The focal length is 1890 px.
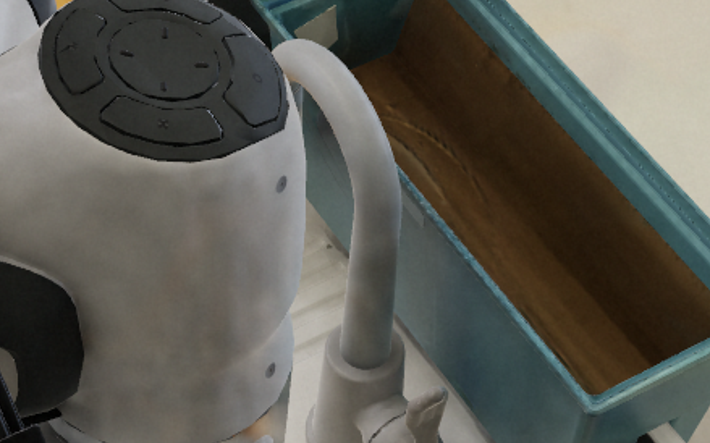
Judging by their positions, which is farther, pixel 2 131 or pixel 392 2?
pixel 392 2

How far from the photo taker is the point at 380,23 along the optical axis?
2.992 feet

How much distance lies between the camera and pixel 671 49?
75.71 inches

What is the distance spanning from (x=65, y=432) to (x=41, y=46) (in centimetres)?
14.2

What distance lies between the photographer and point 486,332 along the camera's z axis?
31.67 inches

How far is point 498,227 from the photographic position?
0.86 metres

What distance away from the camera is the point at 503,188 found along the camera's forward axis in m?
0.88

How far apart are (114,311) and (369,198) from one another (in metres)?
0.24

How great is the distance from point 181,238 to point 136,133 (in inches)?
1.34

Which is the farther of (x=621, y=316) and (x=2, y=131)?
(x=621, y=316)

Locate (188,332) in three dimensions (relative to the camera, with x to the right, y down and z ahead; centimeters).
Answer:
(-4.8, 3.2, 54.9)

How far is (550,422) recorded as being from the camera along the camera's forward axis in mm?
786

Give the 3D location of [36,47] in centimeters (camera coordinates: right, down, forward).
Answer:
(-8.8, -4.8, 52.2)

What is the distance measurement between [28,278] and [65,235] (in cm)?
1.8

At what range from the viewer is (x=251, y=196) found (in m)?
0.53

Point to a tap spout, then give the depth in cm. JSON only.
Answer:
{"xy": [337, 88], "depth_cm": 75.9}

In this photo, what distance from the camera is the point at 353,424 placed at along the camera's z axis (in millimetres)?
870
